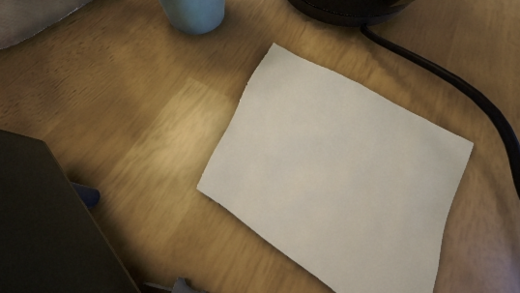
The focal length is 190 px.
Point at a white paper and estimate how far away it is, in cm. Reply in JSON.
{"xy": [346, 216], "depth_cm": 12.3}
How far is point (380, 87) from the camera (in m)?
0.17
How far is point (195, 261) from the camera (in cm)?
12.0
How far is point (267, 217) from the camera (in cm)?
12.3
